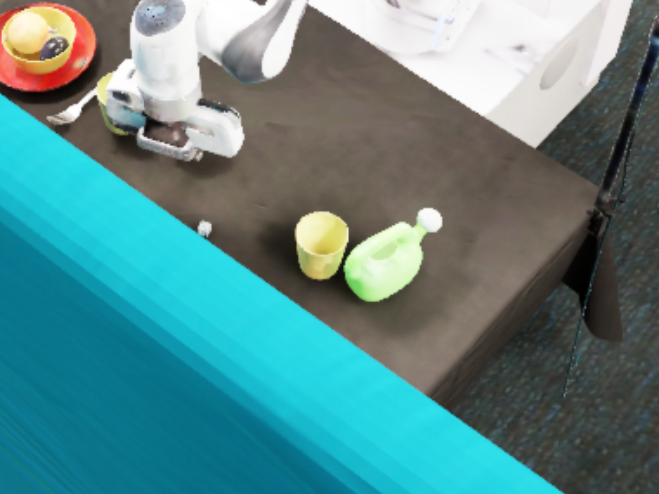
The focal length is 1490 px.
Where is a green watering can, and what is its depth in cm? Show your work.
Pixel: (377, 269)
Opposite edges: (350, 286), (440, 226)
Size in the image = √((440 - 350)² + (286 - 226)²) = 108 px
Real size ≈ 15.2 cm
Distance from the camera = focal length · real size / size in the image = 1490 · 15.2 / 108 = 209.7 cm
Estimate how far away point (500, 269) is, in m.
2.16
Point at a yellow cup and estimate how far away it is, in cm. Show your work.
Pixel: (326, 245)
Opposite edges: (321, 211), (321, 278)
Size in the image = 278 - 211 = 67 px
Real size ≈ 9.6 cm
Distance from the camera = focal length · real size / size in the image = 1490 · 9.6 / 67 = 213.5 cm
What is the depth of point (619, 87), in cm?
306.1
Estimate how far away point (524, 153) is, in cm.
228.5
